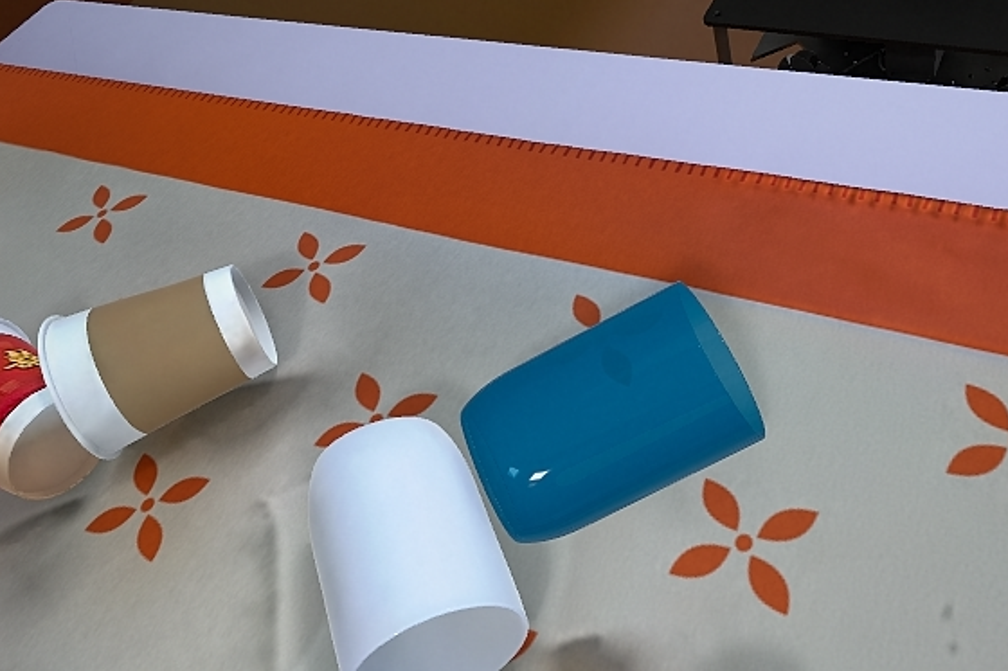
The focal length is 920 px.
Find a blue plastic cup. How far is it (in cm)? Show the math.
Location: (596, 430)
Endpoints: (480, 480), (732, 354)
Span in the image = √((732 − 480)² + (480 − 354)²) = 282 px
Actual span ≈ 10.2 cm
Distance from the camera = focal length × actual span / span in the image = 920 × 10.2 / 282 = 33.3 cm
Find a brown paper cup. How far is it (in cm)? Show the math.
Location: (225, 333)
Endpoints: (54, 401), (257, 300)
Span in the image = √((257 − 54)² + (401 − 300)²) = 227 px
Actual span ≈ 10.4 cm
Distance from the camera = focal length × actual span / span in the image = 920 × 10.4 / 227 = 42.1 cm
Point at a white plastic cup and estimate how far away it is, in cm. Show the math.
Location: (416, 556)
Endpoints: (318, 572), (494, 533)
Span in the image = √((494 − 318)² + (572 − 533)²) = 180 px
Actual span ≈ 6.3 cm
Distance from the camera = focal length × actual span / span in the image = 920 × 6.3 / 180 = 32.2 cm
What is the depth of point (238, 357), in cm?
42.4
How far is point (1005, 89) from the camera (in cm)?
125.6
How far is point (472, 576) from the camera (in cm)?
30.9
